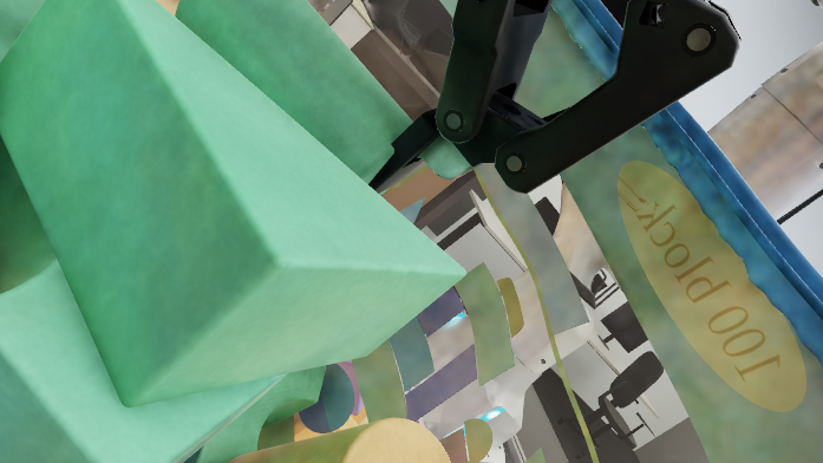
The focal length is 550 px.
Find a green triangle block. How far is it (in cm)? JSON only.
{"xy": [148, 234], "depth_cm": 8.8}
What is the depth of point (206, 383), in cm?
9.8
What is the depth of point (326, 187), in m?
0.108
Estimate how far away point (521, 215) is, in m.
0.209
